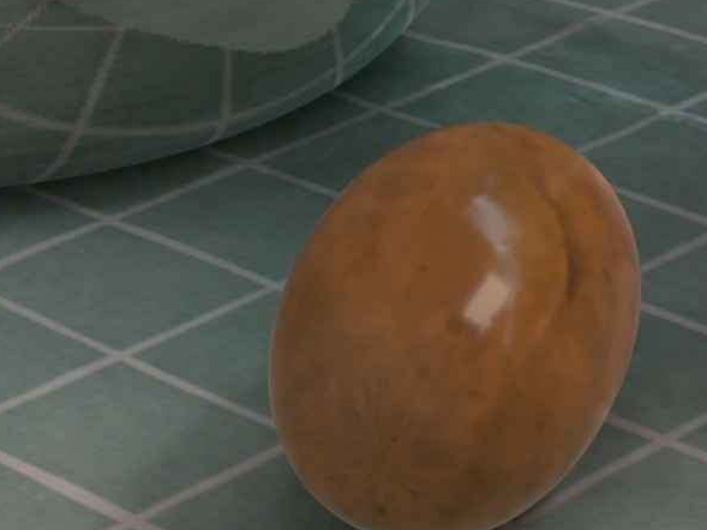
Could you estimate how far the orange brown oval food located at (442, 299) is from the camera?
approx. 18.3 in
Which of the surface at (21, 59) and the surface at (426, 50) is at the greater distance from the camera?
the surface at (426, 50)
Depth-wise, the surface at (639, 386) or the surface at (577, 149): which comes first?
the surface at (639, 386)
Quick check: how far is the surface at (21, 59) from the orange brown oval food located at (442, 299)?
approx. 6.0 in
Measure the straight-line distance from the surface at (639, 386) to the surface at (501, 102).
approx. 5.4 in
